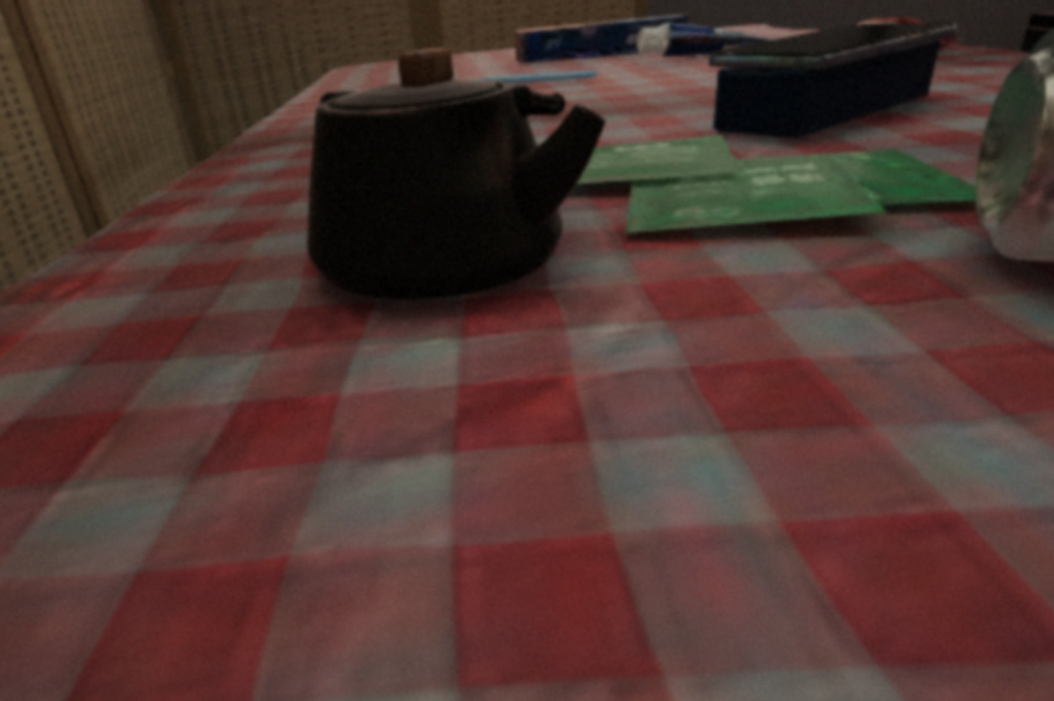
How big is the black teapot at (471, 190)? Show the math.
Actual size ~ 8.8 cm
Edges: (308, 190), (571, 190)
Size in pixels = 571 - 308 = 263 px
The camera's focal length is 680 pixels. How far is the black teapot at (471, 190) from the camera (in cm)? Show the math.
Depth = focal length * actual size / size in pixels = 680 * 8.8 / 263 = 22.8 cm
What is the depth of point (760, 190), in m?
0.282
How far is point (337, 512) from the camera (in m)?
0.140
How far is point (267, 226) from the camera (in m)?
0.332
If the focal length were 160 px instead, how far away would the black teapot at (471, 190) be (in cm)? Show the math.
Depth = focal length * actual size / size in pixels = 160 * 8.8 / 263 = 5.4 cm
